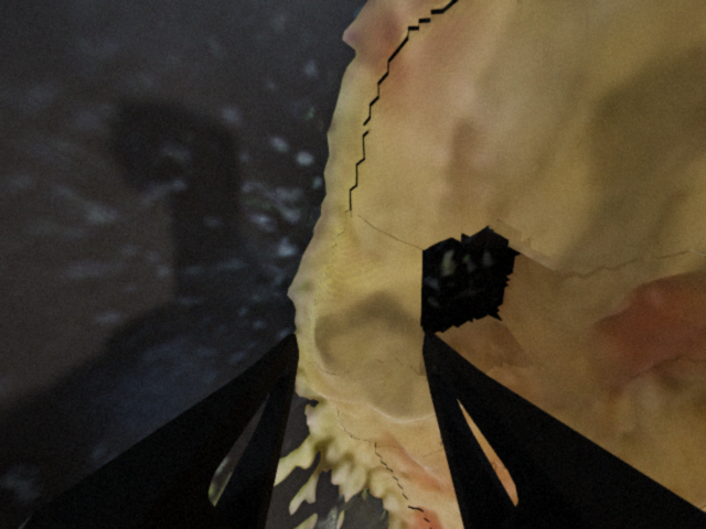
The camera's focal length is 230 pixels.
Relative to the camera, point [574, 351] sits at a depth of 0.11 m.
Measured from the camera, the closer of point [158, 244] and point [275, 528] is point [158, 244].
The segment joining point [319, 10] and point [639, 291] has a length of 0.18 m.
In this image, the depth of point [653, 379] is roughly 0.11 m.
